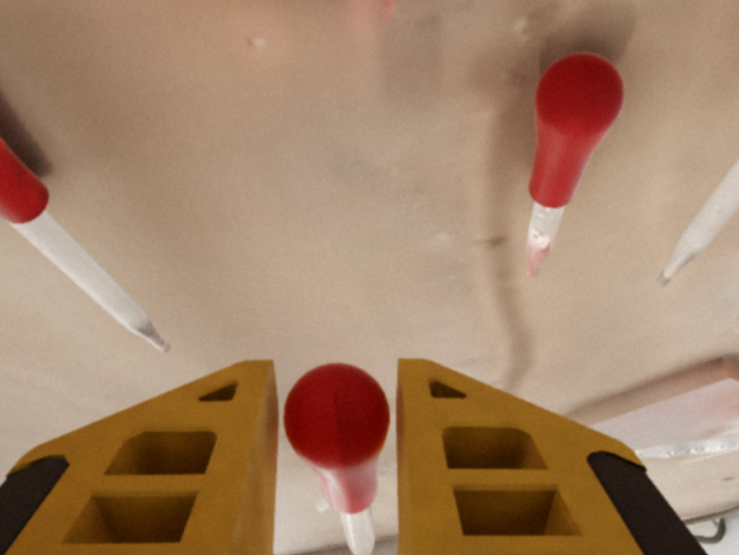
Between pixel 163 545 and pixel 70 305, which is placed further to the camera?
pixel 70 305

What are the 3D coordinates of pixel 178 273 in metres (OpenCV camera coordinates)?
(-0.050, -0.001, 0.180)

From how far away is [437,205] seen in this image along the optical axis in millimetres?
167

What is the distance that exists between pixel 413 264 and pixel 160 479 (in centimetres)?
12.5

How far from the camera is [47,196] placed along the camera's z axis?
5.45 inches

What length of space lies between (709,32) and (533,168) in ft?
0.131

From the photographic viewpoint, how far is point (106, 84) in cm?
12.2

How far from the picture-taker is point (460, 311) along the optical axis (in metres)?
0.219

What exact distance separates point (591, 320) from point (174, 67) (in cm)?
16.8

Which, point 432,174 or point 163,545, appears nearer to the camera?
point 163,545

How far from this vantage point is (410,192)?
16.1 centimetres

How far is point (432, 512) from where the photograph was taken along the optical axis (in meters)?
0.067

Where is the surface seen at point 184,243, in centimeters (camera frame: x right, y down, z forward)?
(-4.5, -0.8, 16.8)

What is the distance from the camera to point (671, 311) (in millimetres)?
238

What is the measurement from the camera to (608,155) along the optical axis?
157 millimetres

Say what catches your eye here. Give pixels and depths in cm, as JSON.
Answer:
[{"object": "tube", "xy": [46, 238], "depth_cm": 14.4}]

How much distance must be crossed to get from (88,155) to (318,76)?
50 millimetres

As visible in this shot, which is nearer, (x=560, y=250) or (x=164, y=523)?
(x=164, y=523)
